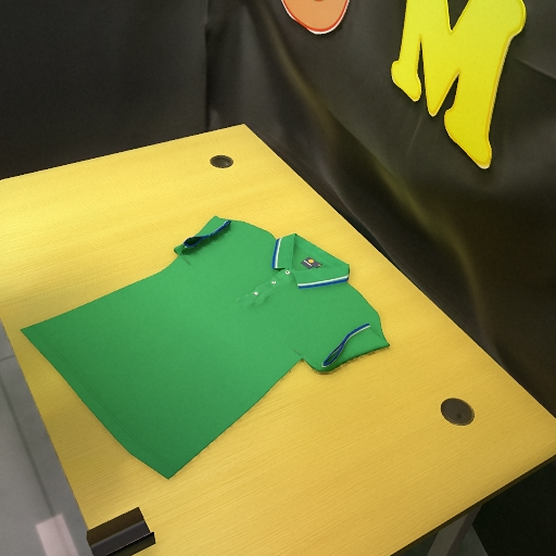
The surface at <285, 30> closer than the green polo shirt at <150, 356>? No.
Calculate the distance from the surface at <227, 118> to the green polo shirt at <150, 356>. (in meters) Around 1.02 metres.
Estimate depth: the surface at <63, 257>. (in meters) Around 1.42 metres.
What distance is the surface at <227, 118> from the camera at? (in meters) Around 2.04 metres.
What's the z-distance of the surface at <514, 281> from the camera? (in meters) Around 1.21 metres.
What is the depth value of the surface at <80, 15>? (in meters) Around 1.75 metres.
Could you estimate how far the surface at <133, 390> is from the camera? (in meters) Around 1.18 metres.
